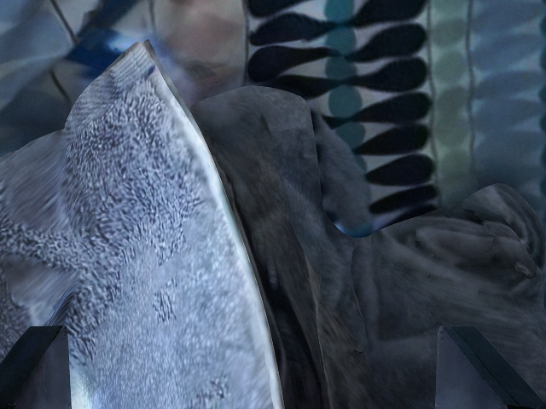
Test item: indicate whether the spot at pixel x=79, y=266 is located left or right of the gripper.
I'm going with left.

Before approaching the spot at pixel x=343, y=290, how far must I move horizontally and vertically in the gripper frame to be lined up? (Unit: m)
The gripper should go 0.049m right and 0.056m down.

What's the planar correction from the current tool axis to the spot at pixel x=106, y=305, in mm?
Move 63mm left and 46mm down.

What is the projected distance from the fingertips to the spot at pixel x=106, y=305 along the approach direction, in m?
0.170m ahead.

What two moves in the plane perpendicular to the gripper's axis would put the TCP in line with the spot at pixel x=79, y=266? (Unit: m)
You'd move 0.075m left and 0.029m down.

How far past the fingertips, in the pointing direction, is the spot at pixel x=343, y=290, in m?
Around 0.224m to go.

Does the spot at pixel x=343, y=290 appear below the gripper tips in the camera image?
No.

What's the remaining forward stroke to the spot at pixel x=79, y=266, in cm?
About 17.1cm.

